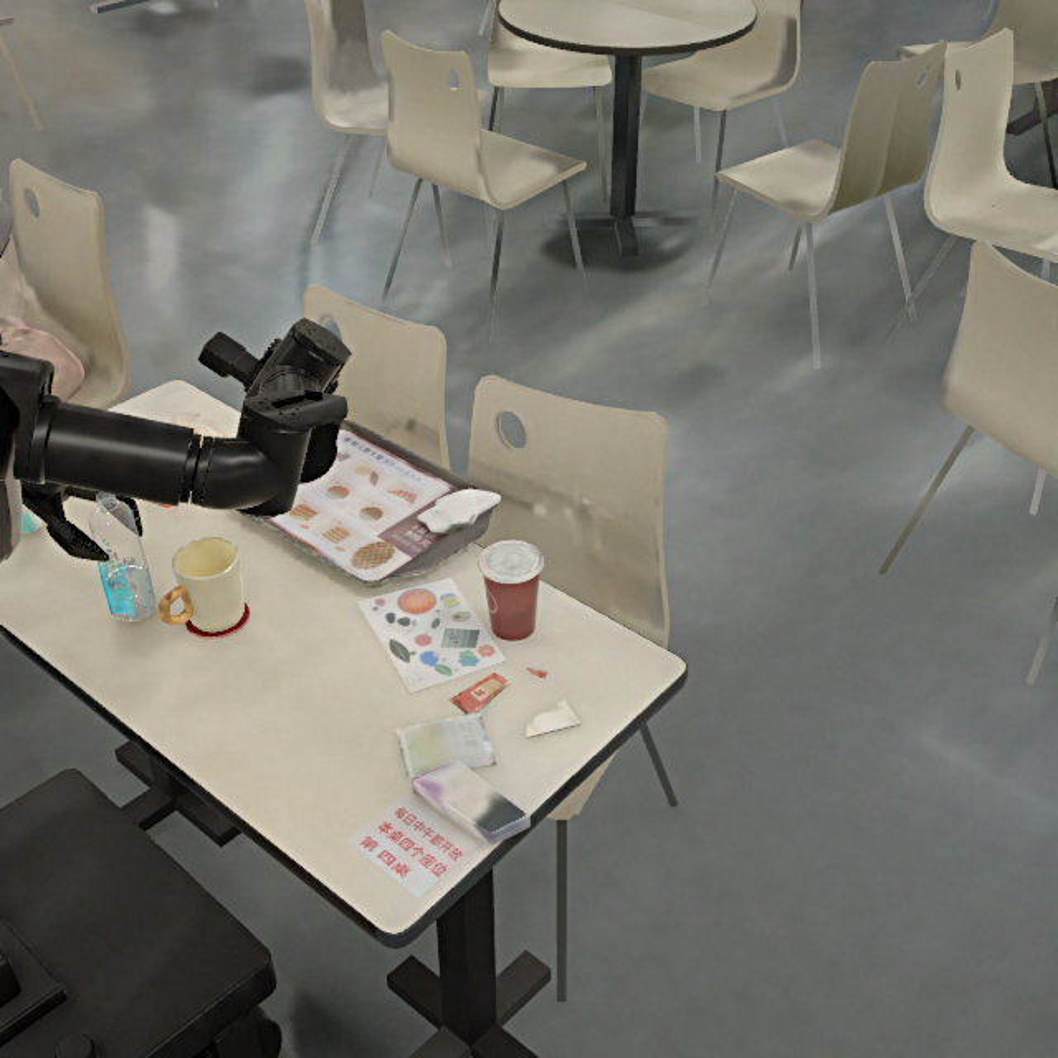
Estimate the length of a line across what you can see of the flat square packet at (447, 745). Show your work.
True span ≈ 11.5 cm
Edges: (401, 753), (489, 739)
Span in pixels = √((489 − 401)² + (753 − 739)²) = 89 px
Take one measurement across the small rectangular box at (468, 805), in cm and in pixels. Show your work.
True span ≈ 6.3 cm
Edges: (457, 823), (485, 781)
Span in pixels = √((485 − 457)² + (823 − 781)²) = 50 px
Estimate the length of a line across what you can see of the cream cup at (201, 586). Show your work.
True span ≈ 13.1 cm
Edges: (201, 537), (201, 629)
Span in pixels = 629 − 537 = 92 px
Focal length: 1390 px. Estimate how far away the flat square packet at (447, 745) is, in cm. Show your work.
Depth = focal length × true span ÷ span in pixels = 1390 × 11.5 ÷ 89 = 179.6 cm
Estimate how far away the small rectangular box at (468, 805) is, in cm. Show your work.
Depth = focal length × true span ÷ span in pixels = 1390 × 6.3 ÷ 50 = 175.1 cm
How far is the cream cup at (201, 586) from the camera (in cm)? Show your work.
Depth = focal length × true span ÷ span in pixels = 1390 × 13.1 ÷ 92 = 197.9 cm
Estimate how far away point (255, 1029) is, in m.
2.104
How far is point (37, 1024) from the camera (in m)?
2.001
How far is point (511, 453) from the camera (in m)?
2.362
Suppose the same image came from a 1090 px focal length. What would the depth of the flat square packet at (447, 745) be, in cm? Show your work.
Depth = focal length × true span ÷ span in pixels = 1090 × 11.5 ÷ 89 = 140.8 cm
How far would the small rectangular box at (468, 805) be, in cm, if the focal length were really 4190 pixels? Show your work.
Depth = focal length × true span ÷ span in pixels = 4190 × 6.3 ÷ 50 = 527.9 cm
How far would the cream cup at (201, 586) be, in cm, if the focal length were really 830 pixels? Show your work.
Depth = focal length × true span ÷ span in pixels = 830 × 13.1 ÷ 92 = 118.2 cm
